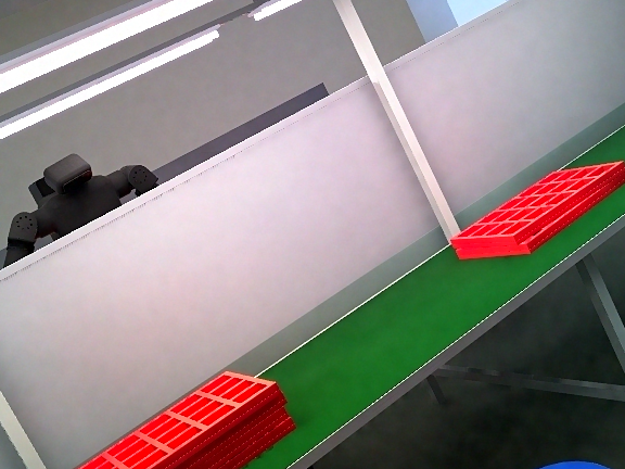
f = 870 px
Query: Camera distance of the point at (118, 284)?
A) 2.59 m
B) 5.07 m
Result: A)
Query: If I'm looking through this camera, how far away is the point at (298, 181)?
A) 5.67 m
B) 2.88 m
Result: B)
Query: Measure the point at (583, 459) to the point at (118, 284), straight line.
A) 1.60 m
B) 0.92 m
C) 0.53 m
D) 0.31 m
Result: A)
